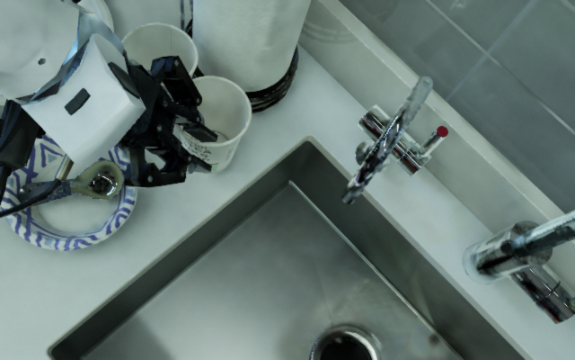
Prompt: Let me know the depth of the faucet at (418,152). Use cm. Roughly is fine.
Response: 64

Prompt: Figure out whether the surface at (530,170) or the surface at (321,173) is nearer the camera.
Response: surface at (530,170)

Prompt: What's the depth to the surface at (84,103) in cm? Roughly is fine.
Response: 37

Prompt: ok so the surface at (565,296) and the surface at (431,215), which one is further away from the camera in this shot
Response: surface at (431,215)

